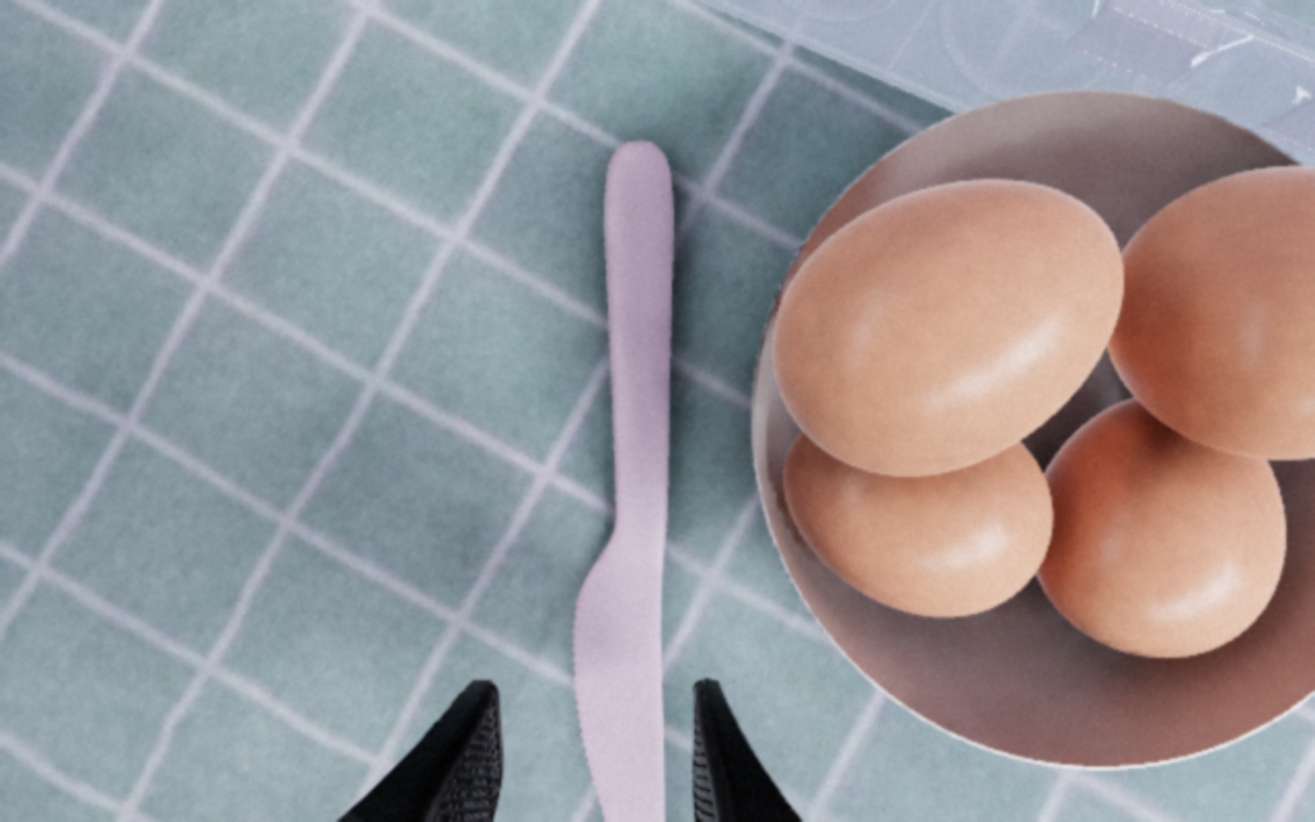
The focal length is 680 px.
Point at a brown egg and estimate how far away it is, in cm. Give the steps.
Pixel: (903, 331)
Edge pixels: (889, 201), (1011, 445)
Span in pixels = √((1011 − 889)² + (445 − 201)²) = 273 px
Real span ≈ 3.9 cm
Depth = focal length × real span ÷ span in pixels = 680 × 3.9 ÷ 273 = 9.7 cm
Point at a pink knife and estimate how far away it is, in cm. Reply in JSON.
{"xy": [603, 631], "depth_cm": 15.9}
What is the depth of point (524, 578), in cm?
16.3
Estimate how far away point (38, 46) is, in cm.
16.8
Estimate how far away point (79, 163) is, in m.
0.167
